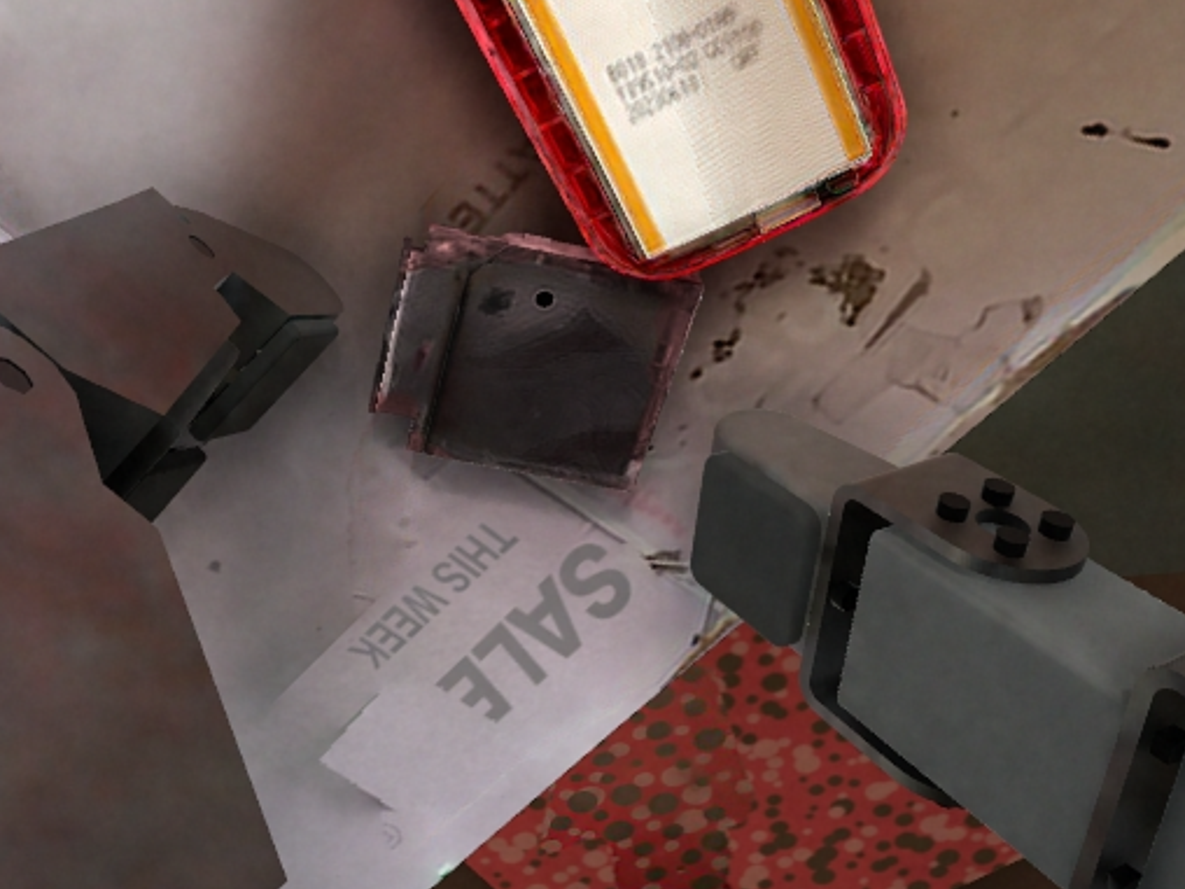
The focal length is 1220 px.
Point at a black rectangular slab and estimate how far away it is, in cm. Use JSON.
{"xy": [572, 358], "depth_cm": 18.5}
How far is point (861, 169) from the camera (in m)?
0.170
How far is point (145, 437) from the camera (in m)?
0.109
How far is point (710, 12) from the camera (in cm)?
15.6
